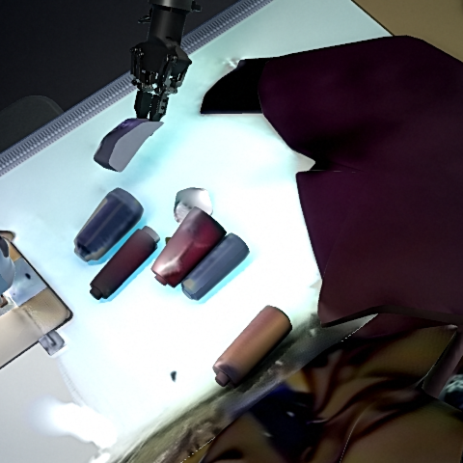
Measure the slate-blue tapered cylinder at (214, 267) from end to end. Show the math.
Physical size ≈ 11.1 cm
Edge pixels: (186, 296), (242, 240)
Size in the image = √((242 − 186)² + (296 − 240)²) = 79 px
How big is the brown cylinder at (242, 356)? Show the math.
Physical size ≈ 13.0 cm
Edge pixels: (218, 383), (284, 312)
Size in the image = √((284 − 218)² + (383 − 312)²) = 97 px
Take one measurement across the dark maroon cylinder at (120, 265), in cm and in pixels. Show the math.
Physical size ≈ 12.8 cm
Edge pixels: (91, 295), (155, 231)
Size in the image = √((155 − 91)² + (295 − 231)²) = 91 px
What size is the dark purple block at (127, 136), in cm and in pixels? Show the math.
Physical size ≈ 9.5 cm
Edge pixels: (102, 166), (143, 118)
Size in the image = √((143 − 102)² + (166 − 118)²) = 63 px
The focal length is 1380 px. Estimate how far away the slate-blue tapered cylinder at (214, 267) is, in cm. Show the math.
Depth = focal length × physical size / size in the image = 1380 × 11.1 / 79 = 193.9 cm
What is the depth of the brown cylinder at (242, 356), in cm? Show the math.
Depth = focal length × physical size / size in the image = 1380 × 13.0 / 97 = 184.9 cm
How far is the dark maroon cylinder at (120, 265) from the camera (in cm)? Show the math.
Depth = focal length × physical size / size in the image = 1380 × 12.8 / 91 = 194.1 cm
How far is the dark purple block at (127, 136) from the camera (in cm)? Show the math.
Depth = focal length × physical size / size in the image = 1380 × 9.5 / 63 = 208.1 cm
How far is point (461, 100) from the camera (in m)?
2.04
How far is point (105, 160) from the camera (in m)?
1.92
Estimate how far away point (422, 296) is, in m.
1.86
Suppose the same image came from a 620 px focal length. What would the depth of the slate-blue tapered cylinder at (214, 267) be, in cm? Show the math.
Depth = focal length × physical size / size in the image = 620 × 11.1 / 79 = 87.1 cm
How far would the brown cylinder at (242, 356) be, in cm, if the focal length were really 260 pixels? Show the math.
Depth = focal length × physical size / size in the image = 260 × 13.0 / 97 = 34.8 cm
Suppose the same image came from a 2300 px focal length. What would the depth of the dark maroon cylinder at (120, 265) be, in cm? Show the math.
Depth = focal length × physical size / size in the image = 2300 × 12.8 / 91 = 323.5 cm
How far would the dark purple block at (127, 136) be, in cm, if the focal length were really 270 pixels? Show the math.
Depth = focal length × physical size / size in the image = 270 × 9.5 / 63 = 40.7 cm
